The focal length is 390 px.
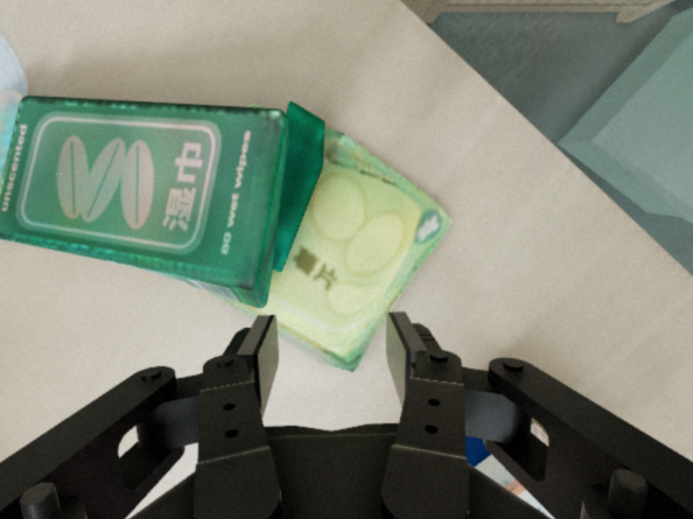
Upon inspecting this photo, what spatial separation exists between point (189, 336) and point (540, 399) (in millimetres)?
241

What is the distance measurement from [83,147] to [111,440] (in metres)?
0.171

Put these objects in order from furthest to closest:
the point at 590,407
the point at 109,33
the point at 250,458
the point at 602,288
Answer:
the point at 602,288, the point at 109,33, the point at 590,407, the point at 250,458

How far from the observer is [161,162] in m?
0.192

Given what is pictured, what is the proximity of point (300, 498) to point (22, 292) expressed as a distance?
0.958 feet

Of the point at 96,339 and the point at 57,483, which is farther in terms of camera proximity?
the point at 96,339

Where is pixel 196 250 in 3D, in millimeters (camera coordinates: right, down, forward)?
(-76, -5, 193)

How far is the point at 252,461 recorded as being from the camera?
0.201 ft

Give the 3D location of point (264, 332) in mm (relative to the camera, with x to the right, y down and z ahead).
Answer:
(-29, 25, 132)

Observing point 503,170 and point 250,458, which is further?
point 503,170

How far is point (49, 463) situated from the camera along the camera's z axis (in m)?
0.071

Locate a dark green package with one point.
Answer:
(172, 205)

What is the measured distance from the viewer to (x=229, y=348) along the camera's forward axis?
13.0cm

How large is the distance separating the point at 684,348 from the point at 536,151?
0.605ft

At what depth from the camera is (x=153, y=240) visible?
0.195 meters

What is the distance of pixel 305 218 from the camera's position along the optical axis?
0.230 m

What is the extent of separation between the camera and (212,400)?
8.2cm

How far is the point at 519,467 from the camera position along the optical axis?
9.7 cm
